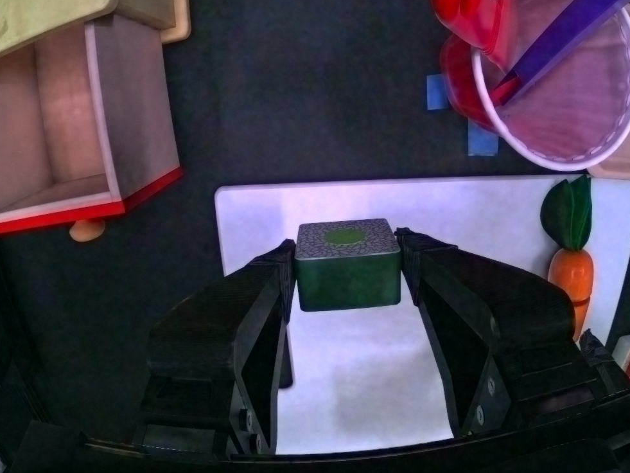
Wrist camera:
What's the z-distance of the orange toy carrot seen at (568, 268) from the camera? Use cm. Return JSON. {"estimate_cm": 24.4}
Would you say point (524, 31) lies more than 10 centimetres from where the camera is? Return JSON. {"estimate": true}
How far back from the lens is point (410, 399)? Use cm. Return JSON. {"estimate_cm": 32.4}
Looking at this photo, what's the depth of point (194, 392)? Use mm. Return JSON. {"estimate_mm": 71}
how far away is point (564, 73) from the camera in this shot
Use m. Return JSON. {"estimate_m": 0.186}
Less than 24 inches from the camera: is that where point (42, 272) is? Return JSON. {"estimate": true}
